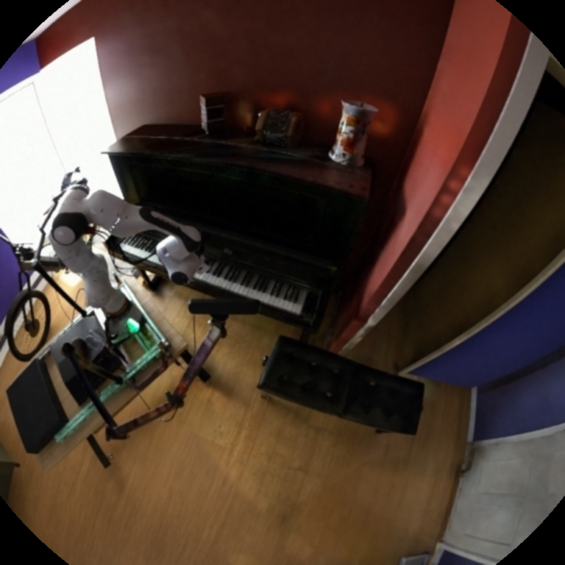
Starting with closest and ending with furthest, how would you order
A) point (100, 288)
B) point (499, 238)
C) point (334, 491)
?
point (100, 288), point (499, 238), point (334, 491)

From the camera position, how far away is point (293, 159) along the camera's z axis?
37.98 inches

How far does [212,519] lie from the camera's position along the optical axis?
1.053 m

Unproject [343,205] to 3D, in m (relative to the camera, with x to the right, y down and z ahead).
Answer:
(0.252, -0.319, 0.958)

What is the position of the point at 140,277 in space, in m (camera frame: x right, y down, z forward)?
(-1.377, -0.046, 2.083)

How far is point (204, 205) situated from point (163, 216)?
57.4 centimetres

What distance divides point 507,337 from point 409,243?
1033mm

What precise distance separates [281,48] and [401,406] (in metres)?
1.958

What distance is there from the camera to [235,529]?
1.027 meters

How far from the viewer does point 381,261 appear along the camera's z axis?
1043 mm

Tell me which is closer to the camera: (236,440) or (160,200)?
(160,200)

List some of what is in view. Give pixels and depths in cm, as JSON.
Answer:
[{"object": "brown concertina", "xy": [290, 126], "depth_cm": 92.4}, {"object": "dark brown box", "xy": [211, 126], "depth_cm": 105.8}, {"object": "bicycle", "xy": [13, 307], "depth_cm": 105.2}, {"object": "black piano", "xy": [291, 270], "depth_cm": 116.3}, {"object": "white patterned vase", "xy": [364, 114], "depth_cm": 77.7}, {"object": "piano bench", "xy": [330, 378], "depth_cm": 125.3}]

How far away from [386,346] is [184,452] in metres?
1.794

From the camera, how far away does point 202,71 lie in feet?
3.008

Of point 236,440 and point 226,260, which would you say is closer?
point 226,260

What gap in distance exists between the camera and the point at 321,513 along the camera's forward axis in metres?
1.134

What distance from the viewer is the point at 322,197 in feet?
3.154

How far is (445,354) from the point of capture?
1336 millimetres
